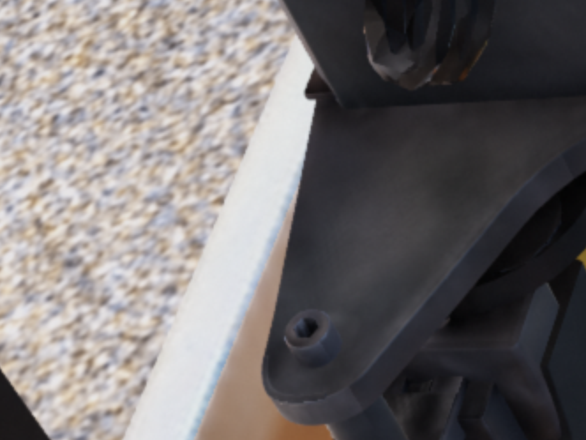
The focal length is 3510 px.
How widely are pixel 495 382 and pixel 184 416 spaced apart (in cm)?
23.4

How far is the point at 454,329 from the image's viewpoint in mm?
339

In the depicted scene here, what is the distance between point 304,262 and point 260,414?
9.96 inches

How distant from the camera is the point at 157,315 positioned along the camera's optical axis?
140.1 cm

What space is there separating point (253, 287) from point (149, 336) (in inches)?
31.92

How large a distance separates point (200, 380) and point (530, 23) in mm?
253

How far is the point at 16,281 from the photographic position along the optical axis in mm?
1451

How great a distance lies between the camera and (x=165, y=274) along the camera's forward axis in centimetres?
141.6

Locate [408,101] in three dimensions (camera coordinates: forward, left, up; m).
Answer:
(0.342, -0.011, 0.012)

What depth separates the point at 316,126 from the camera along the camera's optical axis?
1.136 ft

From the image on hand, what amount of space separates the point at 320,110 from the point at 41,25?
1.227 meters

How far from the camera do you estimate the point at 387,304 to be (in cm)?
32.5

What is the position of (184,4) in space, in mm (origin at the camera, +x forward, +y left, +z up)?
(1534, 47, 94)

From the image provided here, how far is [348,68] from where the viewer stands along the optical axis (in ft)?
1.119

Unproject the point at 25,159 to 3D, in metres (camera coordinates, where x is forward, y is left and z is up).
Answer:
(1.505, 0.115, 0.026)

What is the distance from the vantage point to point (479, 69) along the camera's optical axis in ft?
1.100

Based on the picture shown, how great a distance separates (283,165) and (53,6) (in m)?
0.979

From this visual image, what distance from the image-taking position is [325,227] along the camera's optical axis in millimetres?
336
